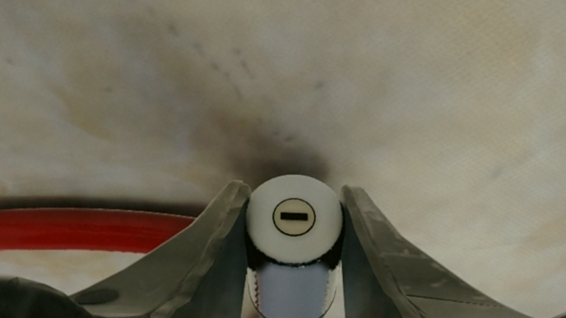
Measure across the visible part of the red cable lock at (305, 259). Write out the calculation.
Physical size: about 2.3 cm
Opposite edges: (246, 251), (339, 264)
Size in the image = sqrt((339 - 246)^2 + (264 - 251)^2) = 94 px
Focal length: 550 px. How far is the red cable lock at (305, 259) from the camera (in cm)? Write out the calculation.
Distance from the camera = focal length * physical size / size in the image = 550 * 2.3 / 94 = 13.5 cm
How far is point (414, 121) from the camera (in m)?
0.138
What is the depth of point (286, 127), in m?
0.141
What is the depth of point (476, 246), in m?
0.183
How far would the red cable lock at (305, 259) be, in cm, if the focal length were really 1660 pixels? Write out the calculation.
Distance from the camera = focal length * physical size / size in the image = 1660 * 2.3 / 94 = 40.6 cm
